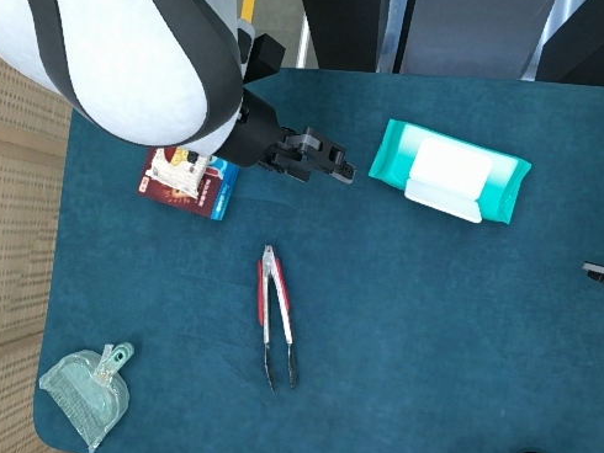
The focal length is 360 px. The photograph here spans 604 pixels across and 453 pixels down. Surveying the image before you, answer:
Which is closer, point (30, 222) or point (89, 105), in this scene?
point (89, 105)

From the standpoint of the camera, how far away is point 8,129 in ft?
2.958

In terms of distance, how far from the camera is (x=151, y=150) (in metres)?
0.581

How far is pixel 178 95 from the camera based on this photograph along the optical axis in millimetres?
181

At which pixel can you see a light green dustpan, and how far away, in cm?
(81, 376), 60.9 cm

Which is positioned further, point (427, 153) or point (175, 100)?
point (427, 153)

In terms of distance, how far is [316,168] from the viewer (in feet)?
1.323

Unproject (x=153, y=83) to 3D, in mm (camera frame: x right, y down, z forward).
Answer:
(-71, -68, 173)

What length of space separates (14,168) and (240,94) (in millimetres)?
1014

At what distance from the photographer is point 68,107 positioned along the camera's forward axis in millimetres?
1070

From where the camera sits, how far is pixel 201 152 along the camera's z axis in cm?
34.4

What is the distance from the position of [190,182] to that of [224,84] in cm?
37.7

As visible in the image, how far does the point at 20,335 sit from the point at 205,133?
1113 mm

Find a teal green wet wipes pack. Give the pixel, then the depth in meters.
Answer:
(436, 166), 0.514 meters

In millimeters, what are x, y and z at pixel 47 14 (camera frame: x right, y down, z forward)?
(-108, -90, 154)

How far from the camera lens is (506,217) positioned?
1.701 ft

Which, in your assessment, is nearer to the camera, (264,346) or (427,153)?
(427,153)

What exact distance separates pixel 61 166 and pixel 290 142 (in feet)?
3.271

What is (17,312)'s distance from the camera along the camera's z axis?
0.977m
